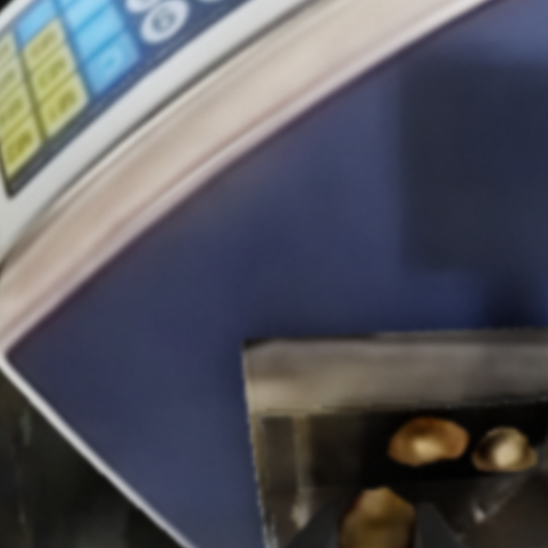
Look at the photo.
Query: How far does the camera sit from the walnut at <383, 517>?
Result: Depth: 9.8 centimetres.
Query: How far does the camera sit from the weighing scale at <528, 90>?
Result: Depth: 11.2 centimetres.
Query: How far does the camera sit from the spot at pixel <82, 14>?
Result: Depth: 16.3 centimetres.
Query: How far does the camera sit from the spot at pixel <351, 209>?
Result: Depth: 12.1 centimetres.
Query: How far does the camera sit from the spot at pixel <248, 167>?
Result: Depth: 11.9 centimetres.
Query: How far does the camera sit from the spot at pixel <48, 32>?
Result: Depth: 16.8 centimetres.
